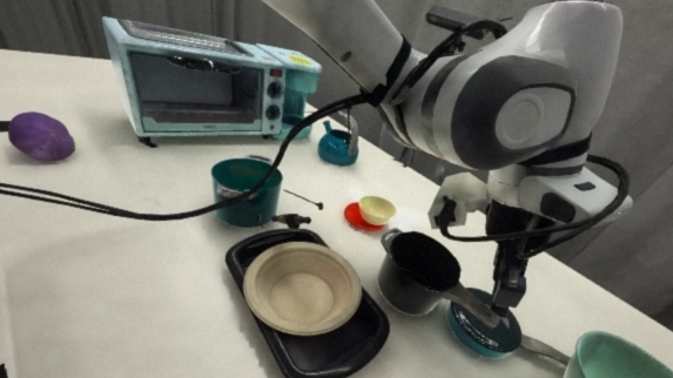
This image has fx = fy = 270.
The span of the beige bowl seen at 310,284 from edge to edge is 15.5cm.
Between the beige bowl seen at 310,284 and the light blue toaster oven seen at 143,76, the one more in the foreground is the beige bowl.
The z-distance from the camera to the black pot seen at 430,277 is 48.4cm.
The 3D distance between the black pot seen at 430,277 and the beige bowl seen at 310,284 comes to 20.9cm.
